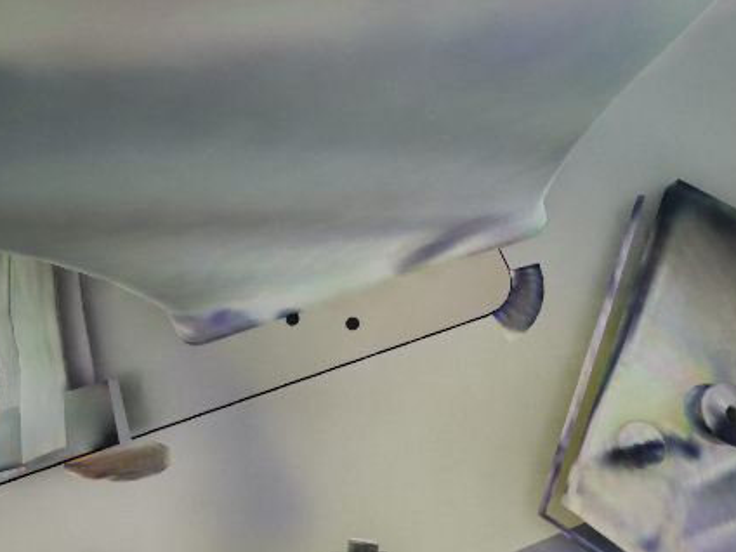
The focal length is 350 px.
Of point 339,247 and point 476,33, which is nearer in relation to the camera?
point 476,33

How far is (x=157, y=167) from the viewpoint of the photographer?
6.2 centimetres

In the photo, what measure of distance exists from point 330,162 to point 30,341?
0.136m

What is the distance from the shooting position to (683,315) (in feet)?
0.436

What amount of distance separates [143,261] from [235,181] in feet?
0.123

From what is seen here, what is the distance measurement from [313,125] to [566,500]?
138 mm

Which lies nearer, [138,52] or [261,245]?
[138,52]

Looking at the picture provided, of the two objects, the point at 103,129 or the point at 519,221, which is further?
the point at 519,221

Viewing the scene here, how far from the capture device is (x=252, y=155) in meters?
0.067

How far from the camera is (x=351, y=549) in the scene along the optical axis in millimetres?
81

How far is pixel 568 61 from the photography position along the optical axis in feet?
0.237

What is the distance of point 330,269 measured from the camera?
0.446ft

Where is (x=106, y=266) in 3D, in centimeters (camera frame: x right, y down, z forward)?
(-6.4, -0.2, 8.5)

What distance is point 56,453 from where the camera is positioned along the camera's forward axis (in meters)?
0.116

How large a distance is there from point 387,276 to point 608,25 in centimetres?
10.0

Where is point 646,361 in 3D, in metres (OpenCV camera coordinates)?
(0.103, 0.032, 0.127)

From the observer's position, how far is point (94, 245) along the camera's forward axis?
7.7 cm
